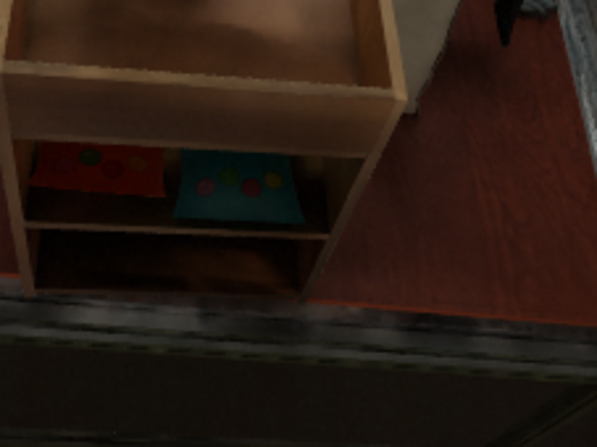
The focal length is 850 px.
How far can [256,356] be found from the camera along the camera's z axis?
102.0 cm

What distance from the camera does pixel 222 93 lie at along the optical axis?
2.146 feet

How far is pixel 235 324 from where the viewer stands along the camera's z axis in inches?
39.70

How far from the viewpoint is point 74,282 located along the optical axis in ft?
3.126

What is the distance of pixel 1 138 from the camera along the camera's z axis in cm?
68.7

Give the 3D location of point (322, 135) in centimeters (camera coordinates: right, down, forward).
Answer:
(2.0, -7.4, 71.3)

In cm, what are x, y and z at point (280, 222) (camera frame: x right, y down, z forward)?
(-1.9, -0.2, 85.4)

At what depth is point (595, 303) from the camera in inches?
43.57

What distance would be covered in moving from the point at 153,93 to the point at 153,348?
430mm

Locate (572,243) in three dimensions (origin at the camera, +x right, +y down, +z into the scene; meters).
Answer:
(0.365, 0.026, 1.145)

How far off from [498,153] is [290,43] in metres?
0.503

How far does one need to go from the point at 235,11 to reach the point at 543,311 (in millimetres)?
562

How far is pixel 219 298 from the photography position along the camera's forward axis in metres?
1.020

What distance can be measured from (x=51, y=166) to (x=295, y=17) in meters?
0.271

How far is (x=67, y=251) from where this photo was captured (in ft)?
3.180

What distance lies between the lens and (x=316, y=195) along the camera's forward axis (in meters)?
0.893

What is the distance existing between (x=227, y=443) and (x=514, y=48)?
834 millimetres
